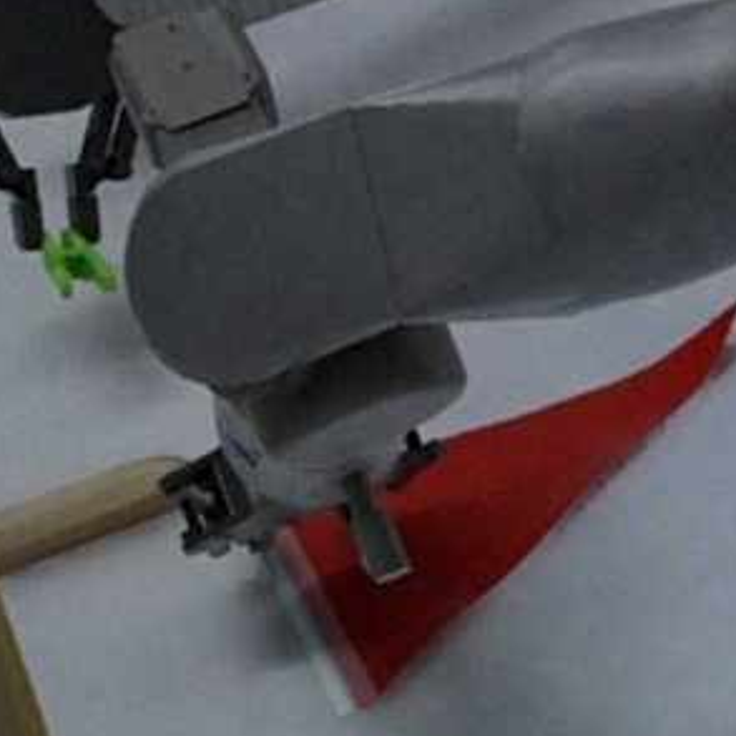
The green clip near column 71, row 249 is how far from the camera, in millimeters? Just the number.
=> 1206
What's the spatial distance between the spot at pixel column 616, row 405 and the green clip near column 71, row 249, in millimeters? Just the number.
=> 218
What's the camera depth reading for the spot at pixel column 234, row 259, in millimeters? Just the number.
=> 796
